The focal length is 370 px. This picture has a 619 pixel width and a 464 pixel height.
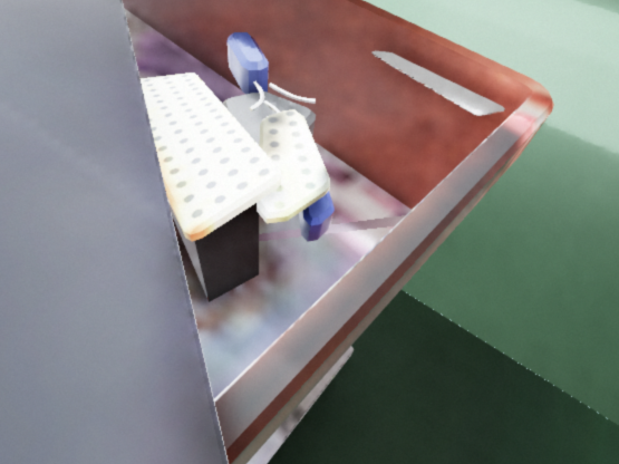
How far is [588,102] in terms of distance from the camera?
124.7 cm

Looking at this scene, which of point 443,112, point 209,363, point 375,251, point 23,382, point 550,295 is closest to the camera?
point 23,382

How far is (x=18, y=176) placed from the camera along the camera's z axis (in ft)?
0.297

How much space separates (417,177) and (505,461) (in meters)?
0.596

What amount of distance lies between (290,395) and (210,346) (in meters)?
0.100

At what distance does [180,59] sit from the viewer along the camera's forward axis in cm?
29.5

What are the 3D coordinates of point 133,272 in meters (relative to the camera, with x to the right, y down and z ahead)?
(-0.037, 0.008, 0.079)

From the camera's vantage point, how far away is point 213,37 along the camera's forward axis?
0.274 m

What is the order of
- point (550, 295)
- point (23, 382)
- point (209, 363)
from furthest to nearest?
point (550, 295), point (209, 363), point (23, 382)

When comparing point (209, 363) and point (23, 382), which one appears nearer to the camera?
point (23, 382)

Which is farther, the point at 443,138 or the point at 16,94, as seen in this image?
the point at 443,138

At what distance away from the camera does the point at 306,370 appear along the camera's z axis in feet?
0.262

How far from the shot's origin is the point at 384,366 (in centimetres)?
66.9

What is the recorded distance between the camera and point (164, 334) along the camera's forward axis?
0.236 ft

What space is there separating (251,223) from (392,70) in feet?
0.367

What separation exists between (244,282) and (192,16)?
22.2 centimetres

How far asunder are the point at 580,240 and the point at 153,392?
1.049 meters

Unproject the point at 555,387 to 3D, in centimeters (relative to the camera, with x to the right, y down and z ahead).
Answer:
(42.7, 26.7, 68.2)

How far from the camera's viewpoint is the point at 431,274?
0.786 meters

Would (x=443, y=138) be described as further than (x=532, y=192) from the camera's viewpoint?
No

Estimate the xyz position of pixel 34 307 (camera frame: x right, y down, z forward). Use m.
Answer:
(-0.053, 0.014, 0.072)

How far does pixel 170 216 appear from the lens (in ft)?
0.290

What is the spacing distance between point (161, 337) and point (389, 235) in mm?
61
